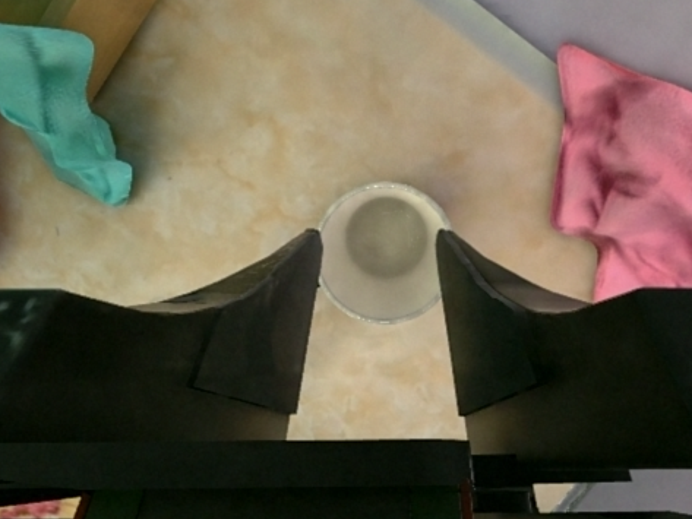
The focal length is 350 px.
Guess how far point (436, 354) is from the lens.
32.6 cm
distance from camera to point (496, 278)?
8.6 cm
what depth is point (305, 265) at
12.6 cm
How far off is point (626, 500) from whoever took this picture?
35.0 cm
